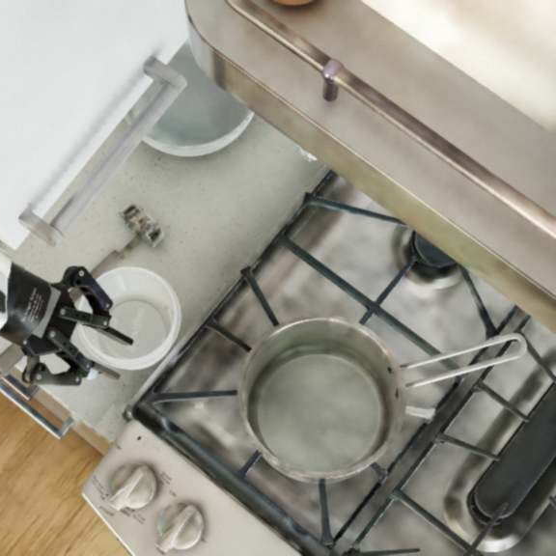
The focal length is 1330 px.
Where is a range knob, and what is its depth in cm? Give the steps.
Pixel: (186, 522)
Endpoints: (178, 549), (182, 502)
Span in the image = √((182 − 178)² + (549 − 502)²) = 47 px
Physical span ≈ 5.2 cm
Distance = focal length × physical span ÷ span in the image = 1330 × 5.2 ÷ 47 = 147.1 cm
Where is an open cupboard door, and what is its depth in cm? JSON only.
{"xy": [5, 134], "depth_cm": 91.6}
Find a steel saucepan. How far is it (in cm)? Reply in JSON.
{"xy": [288, 396], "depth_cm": 148.4}
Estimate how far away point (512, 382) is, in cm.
155.4
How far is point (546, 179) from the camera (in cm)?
74.1
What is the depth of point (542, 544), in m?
1.50
